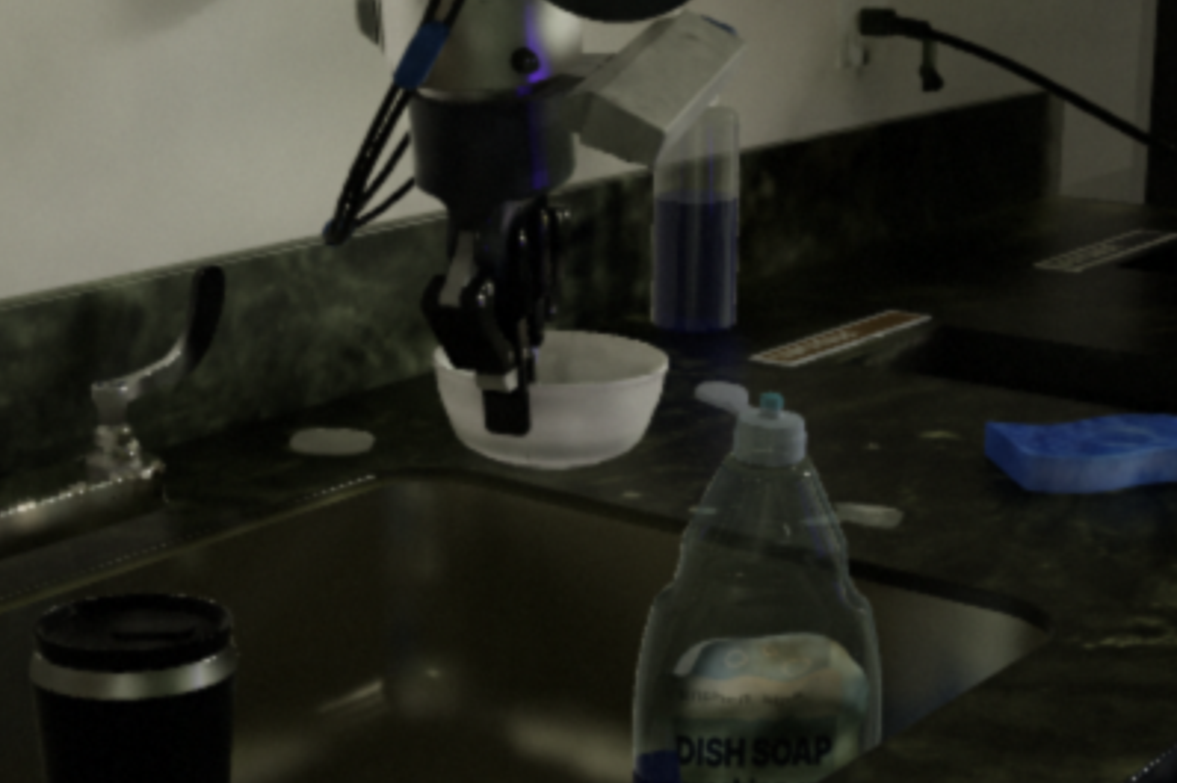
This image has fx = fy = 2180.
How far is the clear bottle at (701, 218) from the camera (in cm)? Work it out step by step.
True size ≈ 5.7 cm
Edges: (653, 217), (738, 219)
Size in pixels = √((738 - 653)² + (219 - 217)²) = 85 px
Distance from the camera = focal length × true size / size in pixels = 2180 × 5.7 / 85 = 146.2 cm
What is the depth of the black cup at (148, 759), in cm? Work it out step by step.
True size ≈ 7.8 cm
Edges: (41, 759), (229, 759)
Size in pixels = 229 - 41 = 188 px
Distance from the camera = focal length × true size / size in pixels = 2180 × 7.8 / 188 = 90.4 cm
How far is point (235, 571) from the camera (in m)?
1.108
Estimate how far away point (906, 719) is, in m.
1.018
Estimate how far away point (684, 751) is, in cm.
93.2
